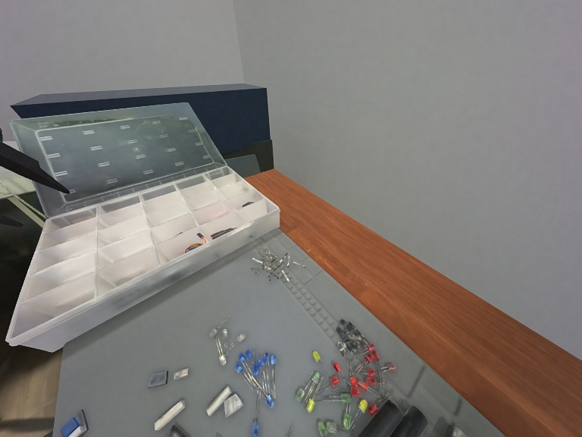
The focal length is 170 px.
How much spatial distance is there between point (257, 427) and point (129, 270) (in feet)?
0.808

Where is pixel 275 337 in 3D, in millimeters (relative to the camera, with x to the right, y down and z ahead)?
(-18, 139, 203)

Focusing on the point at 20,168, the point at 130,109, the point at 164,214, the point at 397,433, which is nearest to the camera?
the point at 397,433

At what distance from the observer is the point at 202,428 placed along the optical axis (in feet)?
0.501

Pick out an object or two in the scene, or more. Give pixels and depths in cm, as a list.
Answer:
- white block [167,416]: 15.3 cm
- gray mat [148,329]: 20.9 cm
- clear storage box [164,190]: 38.3 cm
- black cylinder [390,413]: 15.0 cm

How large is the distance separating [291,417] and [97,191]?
489 mm

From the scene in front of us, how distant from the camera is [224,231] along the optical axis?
0.307 metres

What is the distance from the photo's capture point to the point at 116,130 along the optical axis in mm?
405

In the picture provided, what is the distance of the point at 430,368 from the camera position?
7.20 inches

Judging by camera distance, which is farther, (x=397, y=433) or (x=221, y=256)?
(x=221, y=256)

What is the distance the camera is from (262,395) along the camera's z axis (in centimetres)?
16.5

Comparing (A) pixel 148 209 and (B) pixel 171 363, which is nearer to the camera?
(B) pixel 171 363

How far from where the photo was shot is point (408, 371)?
181 millimetres

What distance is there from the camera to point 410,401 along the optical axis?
0.541 feet

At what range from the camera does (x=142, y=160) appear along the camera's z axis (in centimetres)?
39.8

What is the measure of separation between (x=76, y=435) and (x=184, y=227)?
235mm

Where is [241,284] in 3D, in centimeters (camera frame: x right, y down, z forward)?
(-7.2, 9.6, 25.1)

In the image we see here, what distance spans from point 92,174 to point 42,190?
71 millimetres
